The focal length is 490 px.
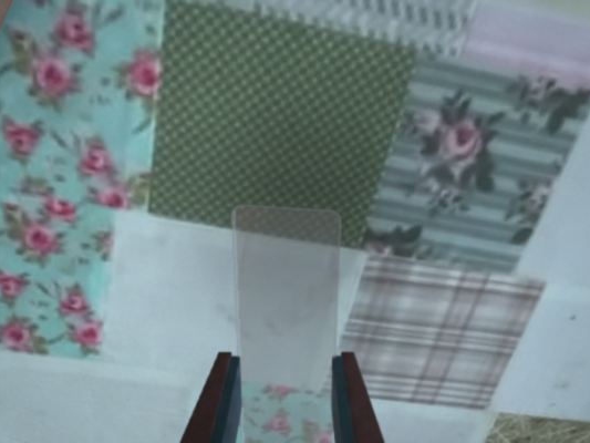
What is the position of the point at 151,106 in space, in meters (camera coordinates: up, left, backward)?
(0.042, 0.053, -0.182)

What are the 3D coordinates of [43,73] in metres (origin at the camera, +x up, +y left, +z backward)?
(0.052, 0.089, -0.176)

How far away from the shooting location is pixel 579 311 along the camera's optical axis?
23.2 centimetres

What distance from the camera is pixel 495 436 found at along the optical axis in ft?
0.875

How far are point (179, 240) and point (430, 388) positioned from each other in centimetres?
14.6

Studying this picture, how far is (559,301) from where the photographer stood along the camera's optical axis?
0.229 meters

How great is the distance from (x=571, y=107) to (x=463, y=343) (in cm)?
11.6

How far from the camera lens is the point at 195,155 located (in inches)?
7.52

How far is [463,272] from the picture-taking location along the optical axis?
220 millimetres

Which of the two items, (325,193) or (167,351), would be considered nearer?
(325,193)

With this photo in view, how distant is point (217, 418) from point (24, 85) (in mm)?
134

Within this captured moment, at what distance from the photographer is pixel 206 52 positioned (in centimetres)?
17.5

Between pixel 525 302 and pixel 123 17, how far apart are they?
8.12 inches

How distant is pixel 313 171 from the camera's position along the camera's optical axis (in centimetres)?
19.6

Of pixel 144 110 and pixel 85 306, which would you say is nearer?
pixel 144 110

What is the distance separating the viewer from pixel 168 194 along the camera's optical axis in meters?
0.198

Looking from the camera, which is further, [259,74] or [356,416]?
[259,74]
